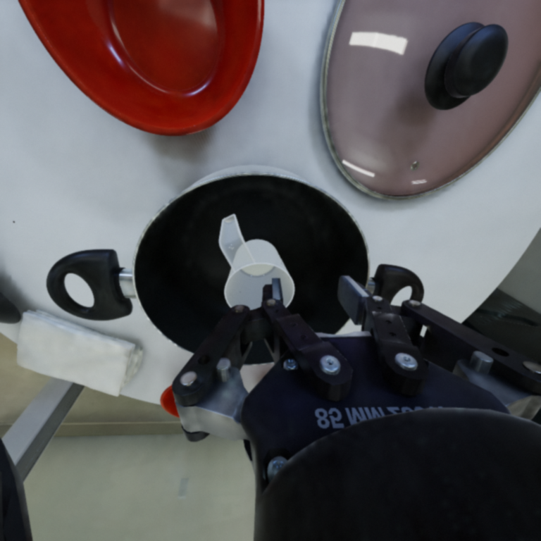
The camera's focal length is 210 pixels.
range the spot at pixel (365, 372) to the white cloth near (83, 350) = 0.456 m.
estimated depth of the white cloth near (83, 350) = 0.352 m.
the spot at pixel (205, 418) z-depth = 0.073 m.
